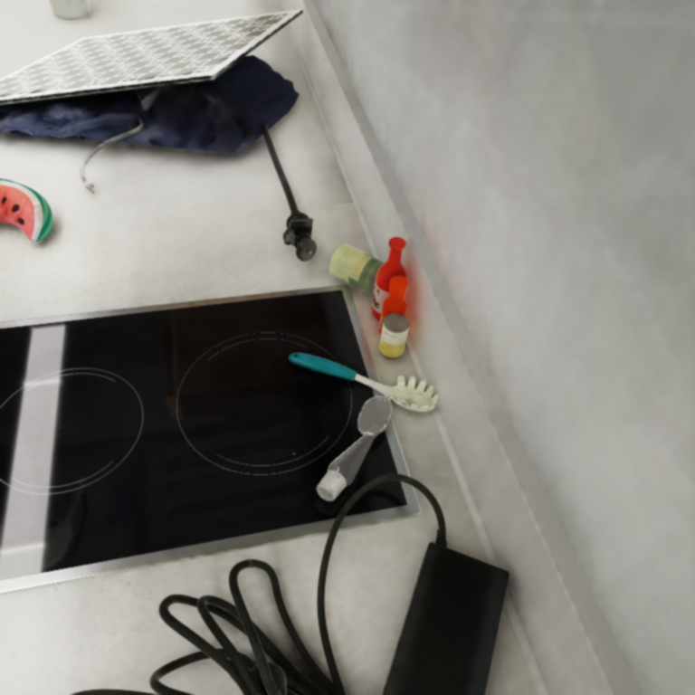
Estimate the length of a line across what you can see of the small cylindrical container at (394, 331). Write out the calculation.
True span ≈ 5.1 cm
Edges: (389, 359), (398, 314)
Span in the image = √((398 - 389)² + (359 - 314)²) = 46 px
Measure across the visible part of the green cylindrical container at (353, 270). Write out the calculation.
True span ≈ 4.0 cm
Edges: (348, 282), (363, 252)
Span in the image = √((363 - 348)² + (282 - 252)²) = 34 px
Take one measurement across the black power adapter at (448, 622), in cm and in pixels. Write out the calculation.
True span ≈ 6.9 cm
Edges: (407, 610), (496, 637)
Span in the image = √((496 - 407)² + (637 - 610)²) = 93 px
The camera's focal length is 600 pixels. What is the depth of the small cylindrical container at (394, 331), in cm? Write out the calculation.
Distance = focal length · true span / span in the image = 600 · 5.1 / 46 = 66.5 cm
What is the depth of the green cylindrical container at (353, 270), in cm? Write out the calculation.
Distance = focal length · true span / span in the image = 600 · 4.0 / 34 = 70.6 cm
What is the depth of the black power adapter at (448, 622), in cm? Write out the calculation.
Distance = focal length · true span / span in the image = 600 · 6.9 / 93 = 44.5 cm
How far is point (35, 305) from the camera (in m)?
0.677
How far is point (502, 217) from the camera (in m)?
0.465
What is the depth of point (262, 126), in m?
0.916
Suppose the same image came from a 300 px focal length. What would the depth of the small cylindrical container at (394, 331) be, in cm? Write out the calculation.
Distance = focal length · true span / span in the image = 300 · 5.1 / 46 = 33.3 cm
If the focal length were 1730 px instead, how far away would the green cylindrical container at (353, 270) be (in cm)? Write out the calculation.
Distance = focal length · true span / span in the image = 1730 · 4.0 / 34 = 203.5 cm
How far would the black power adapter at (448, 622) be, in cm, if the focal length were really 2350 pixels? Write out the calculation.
Distance = focal length · true span / span in the image = 2350 · 6.9 / 93 = 174.4 cm
